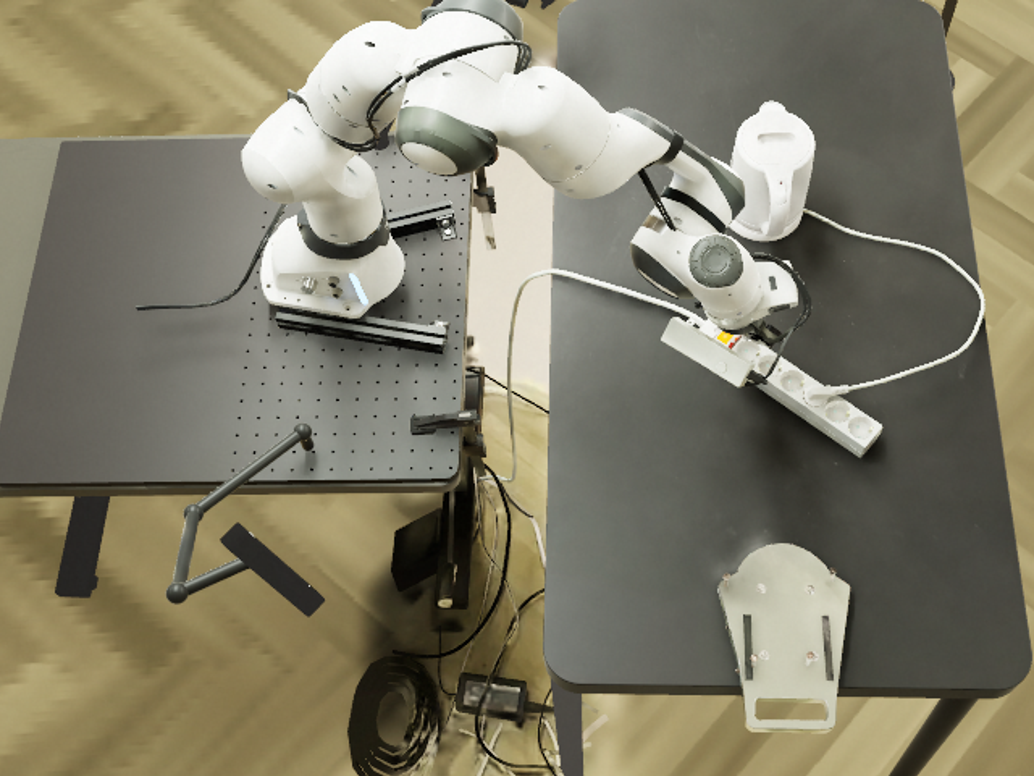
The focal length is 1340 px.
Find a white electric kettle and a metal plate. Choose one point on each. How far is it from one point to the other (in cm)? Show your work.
White electric kettle: at (766, 165), depth ~ 208.0 cm
Metal plate: at (797, 644), depth ~ 190.5 cm
Offset in the image plane ~ 71.7 cm
Depth offset = 208.0 - 190.5 = 17.5 cm
Total distance = sqrt(offset in the image plane**2 + depth offset**2) = sqrt(71.7**2 + 17.5**2) = 73.8 cm
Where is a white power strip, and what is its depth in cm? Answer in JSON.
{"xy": [855, 427], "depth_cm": 205.0}
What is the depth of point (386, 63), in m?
1.548
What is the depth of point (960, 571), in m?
1.970
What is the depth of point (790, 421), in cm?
208.3
